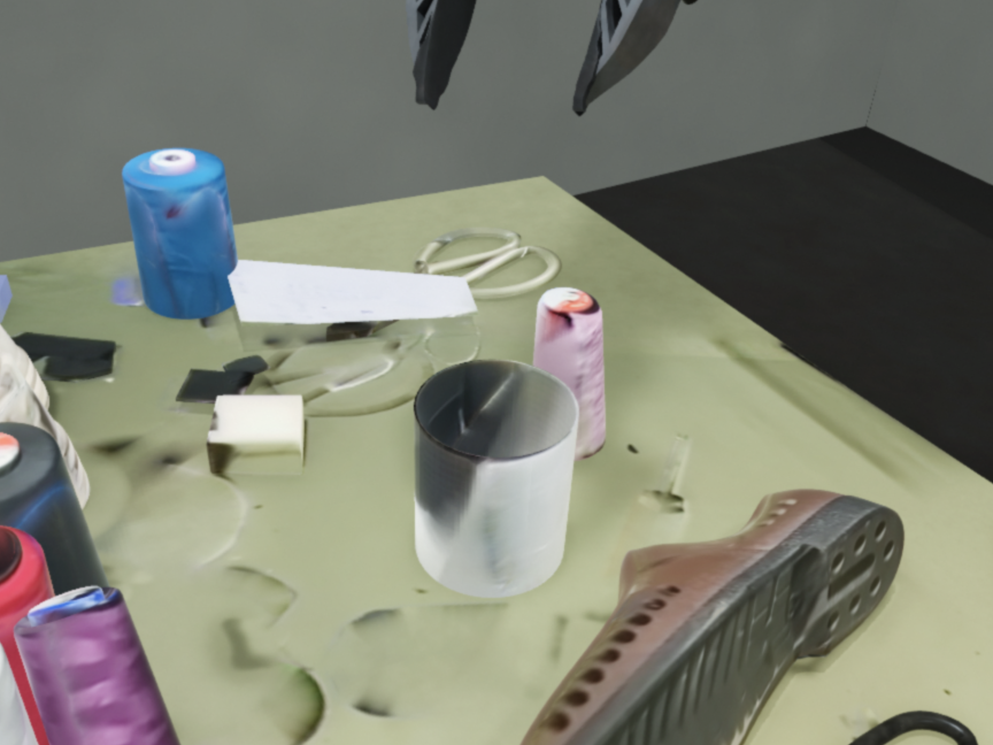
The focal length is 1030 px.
Edge to edge, the round open container spans eight centimetres.
Relative to the camera, the purple thread cone at (106, 691) sits at a depth of forty centimetres.
The longest side of the round open container is approximately thirteen centimetres.
The direct distance between the purple thread cone at (106, 691) and the brown shoe at (747, 589) works out to twenty-seven centimetres.
The brown shoe at (747, 589) sits forty-five centimetres from the camera.
